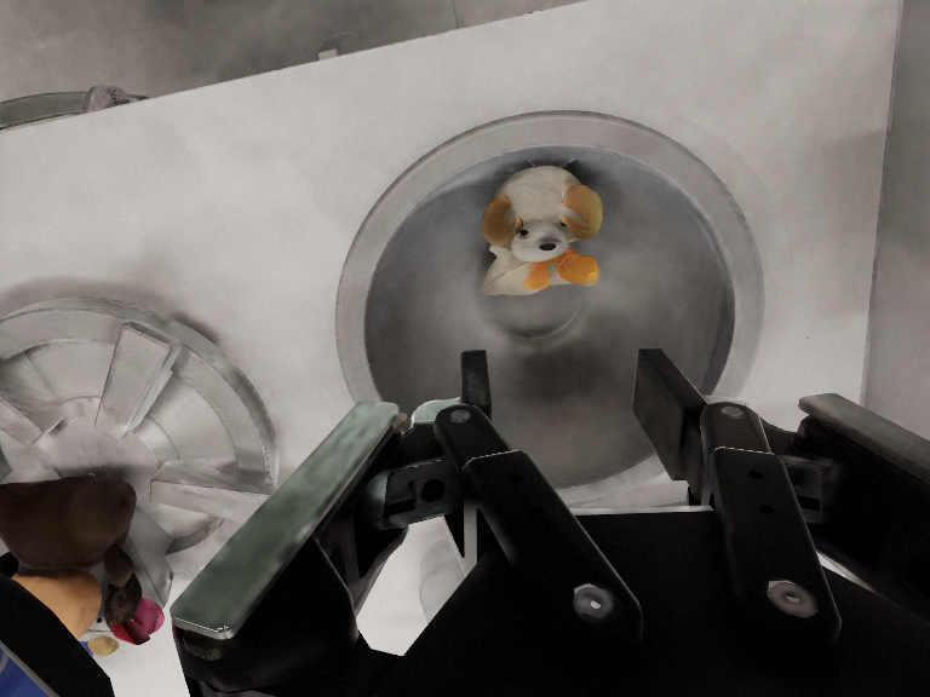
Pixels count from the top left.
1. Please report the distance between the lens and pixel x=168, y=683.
roughly 0.31 m
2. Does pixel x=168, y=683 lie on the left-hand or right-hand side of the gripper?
left
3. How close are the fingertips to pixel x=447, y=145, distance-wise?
roughly 0.09 m
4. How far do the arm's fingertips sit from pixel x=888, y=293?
roughly 0.13 m
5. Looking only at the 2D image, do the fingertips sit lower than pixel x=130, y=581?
no
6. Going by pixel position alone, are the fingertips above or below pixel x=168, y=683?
above
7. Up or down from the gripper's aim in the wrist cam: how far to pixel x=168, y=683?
down: 0.21 m
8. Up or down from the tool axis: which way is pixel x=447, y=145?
up
